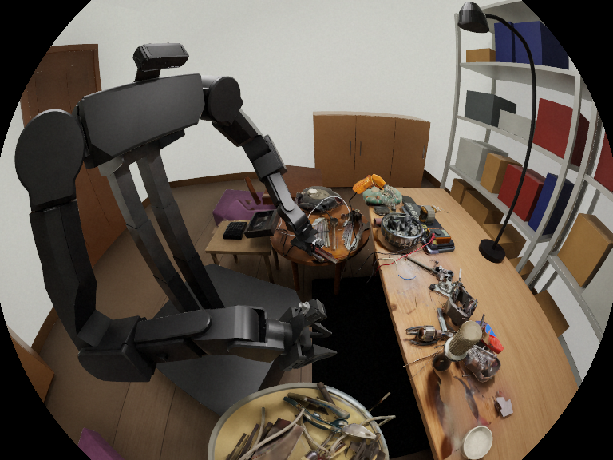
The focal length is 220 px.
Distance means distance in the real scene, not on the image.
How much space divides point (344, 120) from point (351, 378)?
1.977 m

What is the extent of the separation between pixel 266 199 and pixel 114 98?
1.225 m

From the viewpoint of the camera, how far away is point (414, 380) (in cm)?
33.5

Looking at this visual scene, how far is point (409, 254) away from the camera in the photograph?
651 mm

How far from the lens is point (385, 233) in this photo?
662 mm

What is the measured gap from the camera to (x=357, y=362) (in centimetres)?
84.2

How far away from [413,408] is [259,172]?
3.787ft

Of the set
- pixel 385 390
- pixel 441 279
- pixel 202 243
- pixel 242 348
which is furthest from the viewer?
pixel 202 243

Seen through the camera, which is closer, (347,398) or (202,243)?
(347,398)

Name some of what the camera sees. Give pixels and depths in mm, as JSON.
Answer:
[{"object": "grey stator", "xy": [451, 310], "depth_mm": 418}, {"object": "orange soldering gun", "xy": [360, 187], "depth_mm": 774}, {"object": "blue handled pliers", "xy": [352, 430], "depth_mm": 303}, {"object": "black handled brush", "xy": [442, 362], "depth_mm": 327}]

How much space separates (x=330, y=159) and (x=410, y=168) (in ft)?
2.869

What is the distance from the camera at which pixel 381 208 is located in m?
0.850

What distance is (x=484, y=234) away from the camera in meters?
0.702

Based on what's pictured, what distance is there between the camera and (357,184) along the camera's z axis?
778 mm

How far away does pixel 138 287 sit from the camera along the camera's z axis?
121.9cm

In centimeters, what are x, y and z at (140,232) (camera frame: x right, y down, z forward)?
(-39.7, 0.7, 41.5)

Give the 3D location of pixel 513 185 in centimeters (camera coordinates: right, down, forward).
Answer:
(119.2, -25.5, 82.5)

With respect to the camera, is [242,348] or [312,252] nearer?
[242,348]
